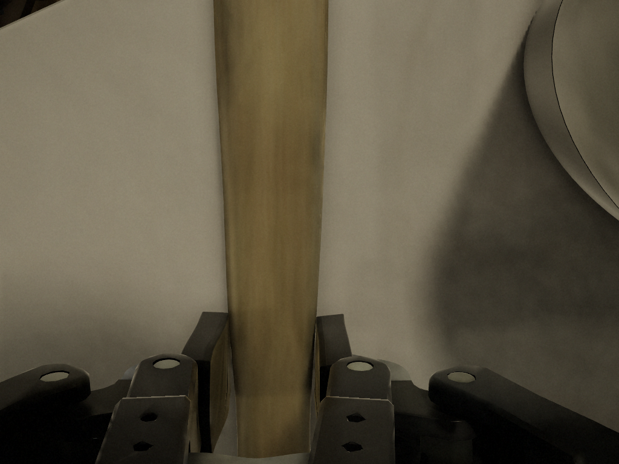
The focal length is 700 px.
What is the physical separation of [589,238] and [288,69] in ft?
0.359

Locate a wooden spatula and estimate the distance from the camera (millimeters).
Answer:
[285,148], 168 millimeters

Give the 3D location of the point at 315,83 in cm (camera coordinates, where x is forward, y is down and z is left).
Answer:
(16.5, -3.5, -0.1)

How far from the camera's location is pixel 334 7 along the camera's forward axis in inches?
7.85

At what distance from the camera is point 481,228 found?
212 millimetres

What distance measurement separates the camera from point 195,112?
8.05 inches

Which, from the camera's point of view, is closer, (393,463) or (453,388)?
(393,463)

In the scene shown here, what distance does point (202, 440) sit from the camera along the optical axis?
14.8cm

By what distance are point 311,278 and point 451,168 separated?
6.2 cm

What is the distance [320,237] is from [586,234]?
0.297ft

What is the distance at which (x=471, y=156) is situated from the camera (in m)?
0.208

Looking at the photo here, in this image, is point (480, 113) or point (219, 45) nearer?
point (219, 45)

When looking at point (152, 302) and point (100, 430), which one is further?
point (152, 302)

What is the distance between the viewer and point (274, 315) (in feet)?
0.575

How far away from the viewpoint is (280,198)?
17.0cm

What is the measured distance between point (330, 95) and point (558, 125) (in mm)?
65

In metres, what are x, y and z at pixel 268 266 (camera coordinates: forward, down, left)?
(0.173, 0.009, 0.010)

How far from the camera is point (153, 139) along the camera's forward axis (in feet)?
0.675
